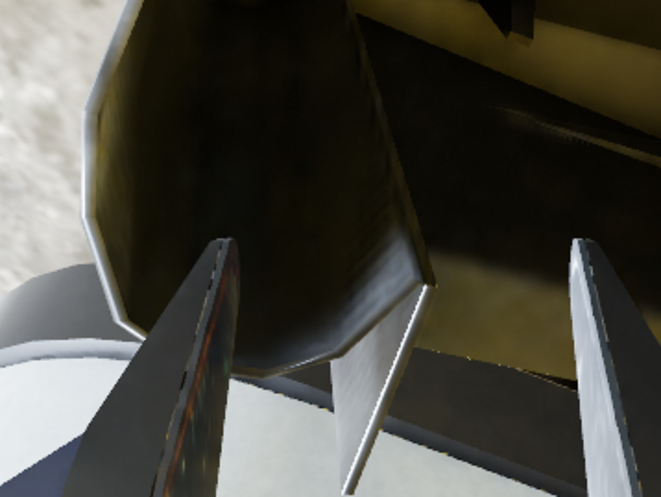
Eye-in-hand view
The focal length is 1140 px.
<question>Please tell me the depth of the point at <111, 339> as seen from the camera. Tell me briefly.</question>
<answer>0.450 metres, roughly.</answer>
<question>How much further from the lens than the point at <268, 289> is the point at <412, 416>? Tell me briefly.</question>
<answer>0.246 metres behind.</answer>
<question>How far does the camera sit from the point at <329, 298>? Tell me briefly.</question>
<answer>Around 0.182 metres.</answer>
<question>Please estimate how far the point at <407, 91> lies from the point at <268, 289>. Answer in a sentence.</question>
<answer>That's roughly 0.096 metres.</answer>
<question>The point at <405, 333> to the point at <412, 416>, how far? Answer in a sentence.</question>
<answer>It's about 0.271 metres.</answer>
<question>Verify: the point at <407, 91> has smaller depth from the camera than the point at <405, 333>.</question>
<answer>no</answer>
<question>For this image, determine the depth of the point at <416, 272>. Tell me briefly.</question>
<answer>Roughly 0.167 metres.</answer>
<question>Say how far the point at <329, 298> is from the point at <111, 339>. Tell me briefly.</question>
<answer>Around 0.282 metres, point to point.</answer>
